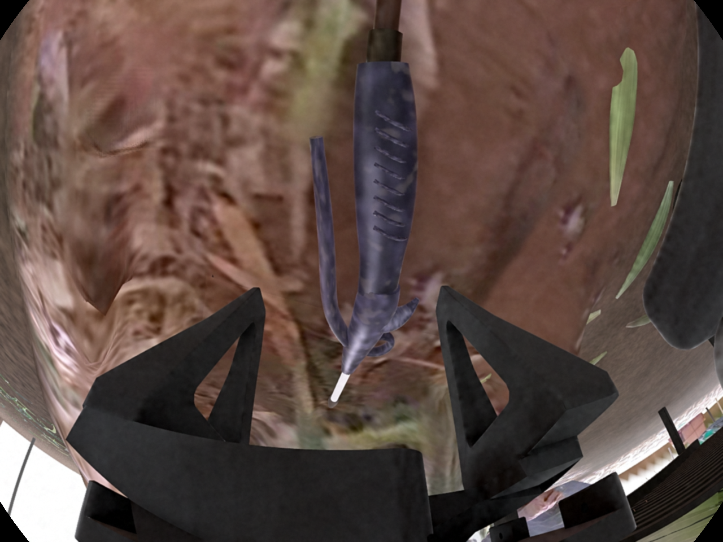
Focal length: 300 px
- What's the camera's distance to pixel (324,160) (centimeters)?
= 12.2
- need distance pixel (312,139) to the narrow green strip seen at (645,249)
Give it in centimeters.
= 27.3
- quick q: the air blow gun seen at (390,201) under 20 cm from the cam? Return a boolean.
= true
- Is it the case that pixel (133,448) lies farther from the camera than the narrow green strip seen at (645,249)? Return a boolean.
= false
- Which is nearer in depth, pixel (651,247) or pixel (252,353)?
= pixel (252,353)
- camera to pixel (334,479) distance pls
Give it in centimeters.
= 3.6
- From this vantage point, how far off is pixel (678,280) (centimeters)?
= 10.7
